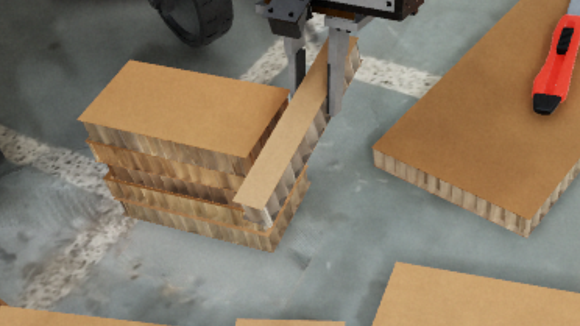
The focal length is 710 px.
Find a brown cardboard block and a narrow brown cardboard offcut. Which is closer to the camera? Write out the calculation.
Brown cardboard block: pixel (211, 116), depth ≈ 63.2 cm
Narrow brown cardboard offcut: pixel (312, 94), depth ≈ 55.9 cm
Depths: 55.9 < 63.2
Closer to the camera: narrow brown cardboard offcut
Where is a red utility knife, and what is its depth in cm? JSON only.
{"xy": [563, 55], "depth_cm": 75.8}
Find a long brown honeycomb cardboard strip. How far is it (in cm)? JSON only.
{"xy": [482, 155], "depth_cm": 70.1}
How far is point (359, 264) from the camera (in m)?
0.672
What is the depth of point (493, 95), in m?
0.752
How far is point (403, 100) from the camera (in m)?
0.806
